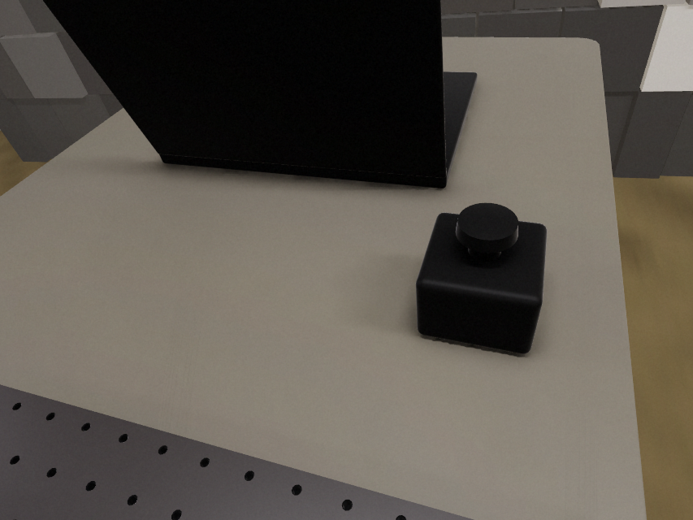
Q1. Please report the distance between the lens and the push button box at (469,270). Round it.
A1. 31 cm

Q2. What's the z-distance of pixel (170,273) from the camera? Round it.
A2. 43 cm

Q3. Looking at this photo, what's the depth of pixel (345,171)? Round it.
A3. 49 cm

